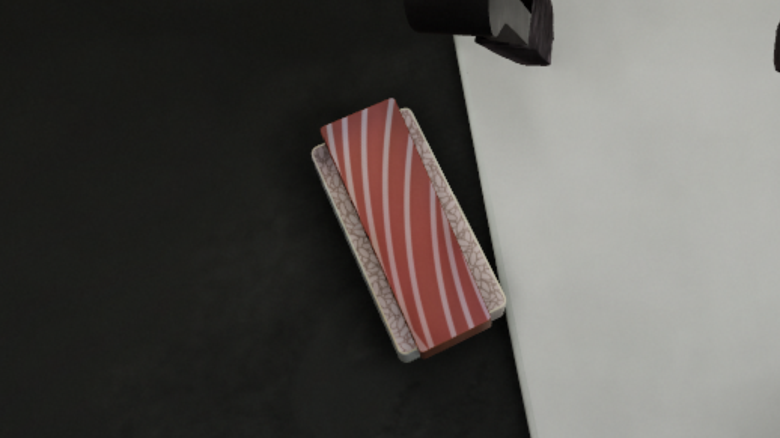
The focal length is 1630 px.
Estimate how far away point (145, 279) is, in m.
0.510
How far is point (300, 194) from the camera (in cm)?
52.2
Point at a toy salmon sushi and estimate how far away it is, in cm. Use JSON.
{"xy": [368, 176], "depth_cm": 49.2}
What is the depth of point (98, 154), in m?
0.521
